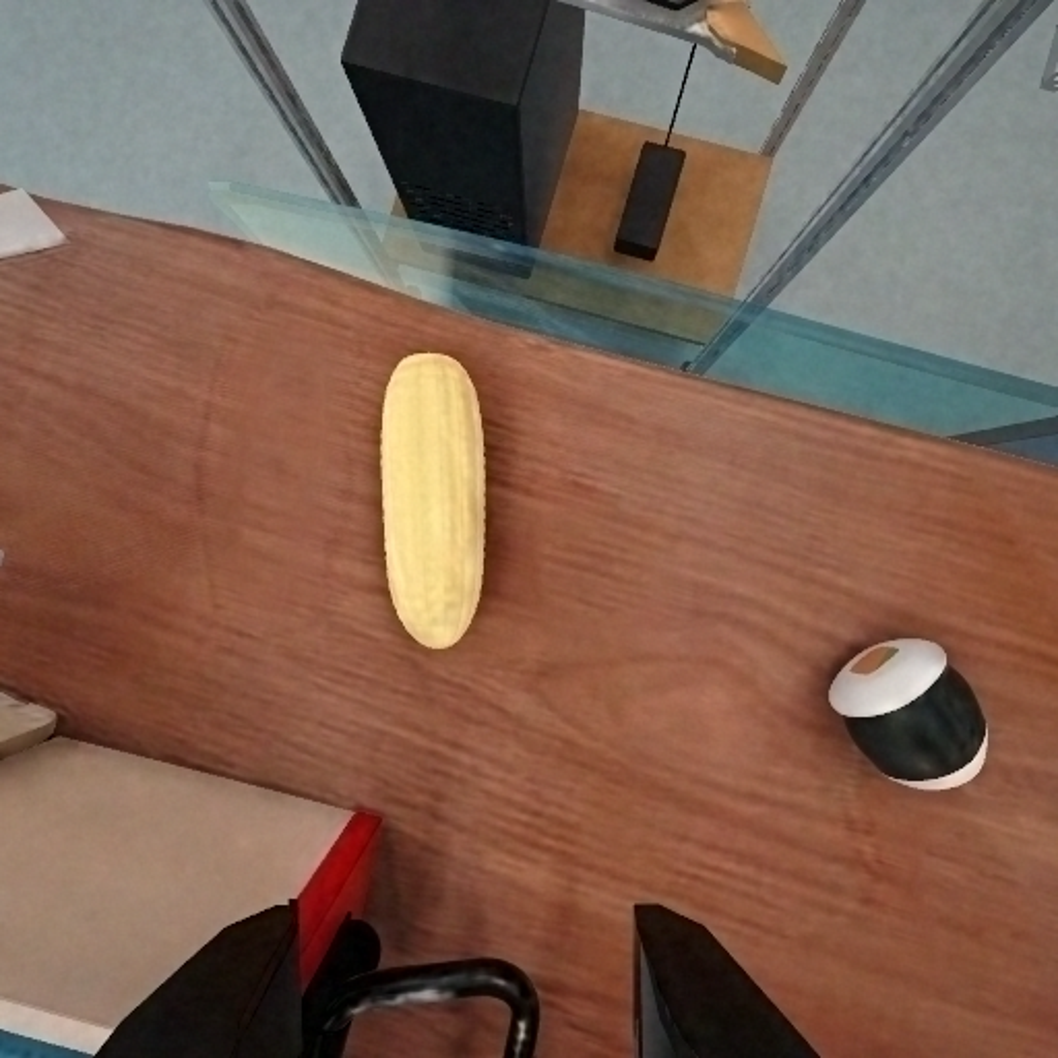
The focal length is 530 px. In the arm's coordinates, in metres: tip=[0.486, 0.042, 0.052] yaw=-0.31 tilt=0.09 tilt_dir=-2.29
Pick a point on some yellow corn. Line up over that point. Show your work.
Yellow corn: pixel (439, 517)
Where the gripper would land: (512, 750)
Gap right in the image ≈ -0.019 m
Gap up in the image ≈ 0.080 m
Image right, in the arm's axes = (cos(yaw), sin(yaw)) = (cos(-0.31), sin(-0.31)) = (0.952, -0.305)
Image up, in the arm's axes = (-sin(yaw), cos(yaw)) = (0.305, 0.952)
Move = gap right * image right + gap up * image up = -0.019 * (0.952, -0.305) + 0.080 * (0.305, 0.952) = (0.006, 0.082) m
Target = tip + move = (0.486, 0.042) + (0.006, 0.082) = (0.492, 0.124) m
Length of the move = sqrt(0.006^2 + 0.082^2) = 0.082 m
Lined up to begin with (within 0.02 m)? 0.082 >= 0.02, so no
